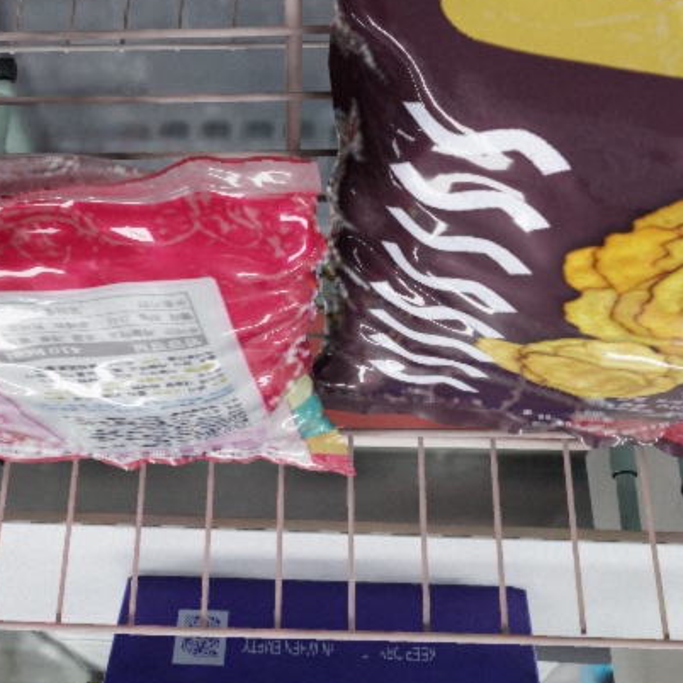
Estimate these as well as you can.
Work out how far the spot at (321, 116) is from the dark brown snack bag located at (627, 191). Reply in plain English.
Approximately 1.458 meters.
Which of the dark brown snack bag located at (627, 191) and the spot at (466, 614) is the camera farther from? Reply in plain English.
the spot at (466, 614)
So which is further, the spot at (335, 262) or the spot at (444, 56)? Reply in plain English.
The spot at (335, 262), I'd say.
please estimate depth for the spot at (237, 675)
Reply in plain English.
Approximately 1.169 meters.
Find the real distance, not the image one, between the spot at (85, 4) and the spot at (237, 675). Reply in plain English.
I get 0.918 meters.
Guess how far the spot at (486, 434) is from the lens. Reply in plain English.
0.382 meters, roughly.
